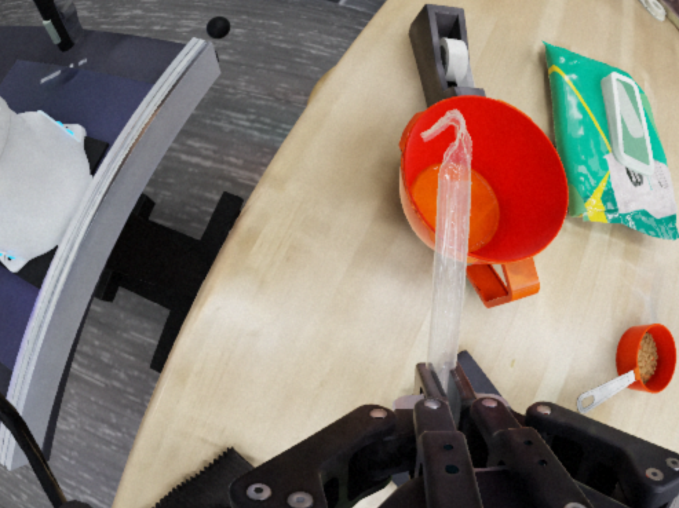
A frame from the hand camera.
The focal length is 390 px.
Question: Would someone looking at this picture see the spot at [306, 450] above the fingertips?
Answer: no

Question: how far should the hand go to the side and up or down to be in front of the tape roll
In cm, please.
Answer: right: 4.9, up: 22.1

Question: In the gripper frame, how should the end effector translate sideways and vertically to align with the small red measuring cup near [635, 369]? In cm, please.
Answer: right: 23.9, down: 6.3

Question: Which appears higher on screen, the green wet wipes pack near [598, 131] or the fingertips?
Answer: the green wet wipes pack near [598, 131]

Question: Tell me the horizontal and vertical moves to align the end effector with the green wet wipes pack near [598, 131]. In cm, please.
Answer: right: 21.9, up: 17.4

